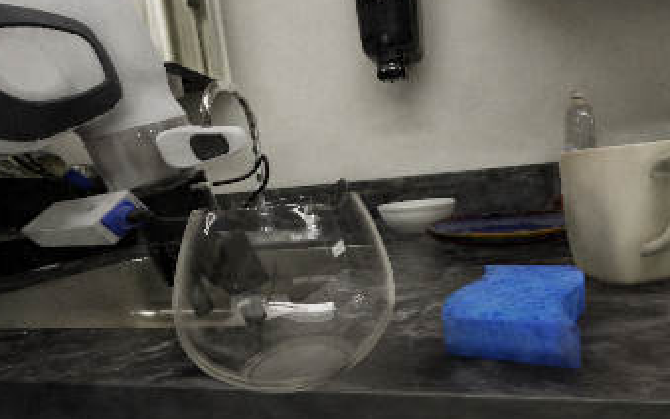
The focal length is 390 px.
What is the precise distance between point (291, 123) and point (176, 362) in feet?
2.16

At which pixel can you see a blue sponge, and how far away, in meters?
(487, 311), 0.207 meters

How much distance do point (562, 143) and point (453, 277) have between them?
1.551 feet

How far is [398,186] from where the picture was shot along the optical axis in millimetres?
777

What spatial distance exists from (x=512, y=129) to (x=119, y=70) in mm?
623

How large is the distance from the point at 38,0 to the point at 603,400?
0.42m

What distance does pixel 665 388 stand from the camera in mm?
149

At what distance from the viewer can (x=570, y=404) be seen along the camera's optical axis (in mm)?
154

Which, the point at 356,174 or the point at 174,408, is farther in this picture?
the point at 356,174

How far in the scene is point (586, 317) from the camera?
232 millimetres

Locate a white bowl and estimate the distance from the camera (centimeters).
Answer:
(416, 210), 63.0 centimeters

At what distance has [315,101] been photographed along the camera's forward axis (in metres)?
0.83

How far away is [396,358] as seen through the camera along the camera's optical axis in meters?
0.22

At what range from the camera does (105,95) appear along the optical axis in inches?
12.74

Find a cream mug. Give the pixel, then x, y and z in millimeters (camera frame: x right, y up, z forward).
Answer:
(643, 214), at (234, -4, 259)

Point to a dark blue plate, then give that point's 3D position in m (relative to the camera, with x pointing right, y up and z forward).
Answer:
(534,222), at (0.321, -0.022, 0.567)

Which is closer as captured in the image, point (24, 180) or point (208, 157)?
point (208, 157)

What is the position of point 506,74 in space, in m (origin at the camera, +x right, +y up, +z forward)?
(0.332, 0.250, 0.695)

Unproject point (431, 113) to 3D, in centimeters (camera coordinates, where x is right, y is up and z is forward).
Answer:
(20.4, 18.5, 75.1)

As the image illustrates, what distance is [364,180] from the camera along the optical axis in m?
0.80

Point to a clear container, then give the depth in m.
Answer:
[267, 267], 0.173 m
